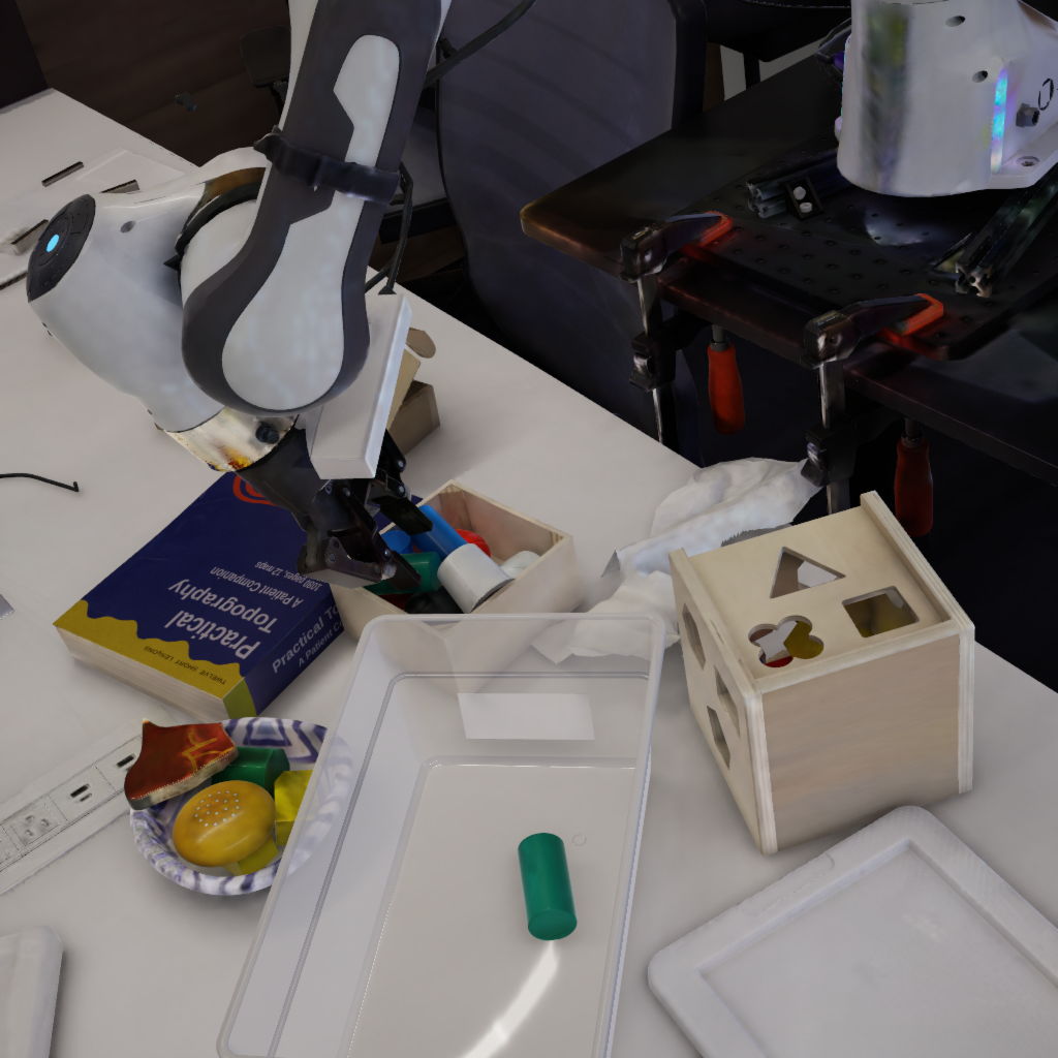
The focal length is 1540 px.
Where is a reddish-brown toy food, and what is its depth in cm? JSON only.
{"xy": [197, 748], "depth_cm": 104.1}
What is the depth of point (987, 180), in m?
1.127
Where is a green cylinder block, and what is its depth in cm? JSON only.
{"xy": [559, 909], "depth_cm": 91.1}
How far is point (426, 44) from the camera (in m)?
0.755
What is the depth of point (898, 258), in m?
1.163
